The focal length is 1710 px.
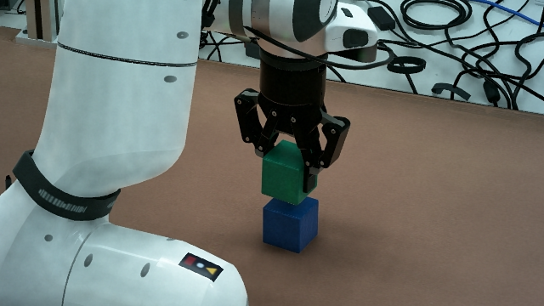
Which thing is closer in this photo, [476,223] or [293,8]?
[293,8]

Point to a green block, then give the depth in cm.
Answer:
(289, 183), 197.0 cm

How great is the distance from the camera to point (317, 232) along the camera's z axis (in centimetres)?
205.1

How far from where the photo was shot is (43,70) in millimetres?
2409

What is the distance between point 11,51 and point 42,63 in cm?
6.0

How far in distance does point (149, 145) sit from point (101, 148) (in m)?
0.036

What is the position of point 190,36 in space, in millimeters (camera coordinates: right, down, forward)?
(-62, -89, 1310)

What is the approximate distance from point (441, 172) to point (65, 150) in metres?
0.951

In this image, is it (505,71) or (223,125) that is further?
(505,71)

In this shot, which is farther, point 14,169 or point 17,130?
point 17,130

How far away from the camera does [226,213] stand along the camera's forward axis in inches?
82.46

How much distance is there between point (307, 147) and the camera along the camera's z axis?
194.3 cm

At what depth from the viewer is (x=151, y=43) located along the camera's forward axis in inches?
50.61

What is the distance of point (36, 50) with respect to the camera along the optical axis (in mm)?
2462

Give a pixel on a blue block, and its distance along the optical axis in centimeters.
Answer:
[299,226], 199.9 centimeters

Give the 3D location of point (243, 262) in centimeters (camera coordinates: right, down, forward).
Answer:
(-3.3, 12.8, 200.5)

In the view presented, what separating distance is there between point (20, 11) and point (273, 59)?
2.650 feet

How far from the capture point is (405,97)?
7.707ft

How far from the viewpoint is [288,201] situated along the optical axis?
1983 millimetres
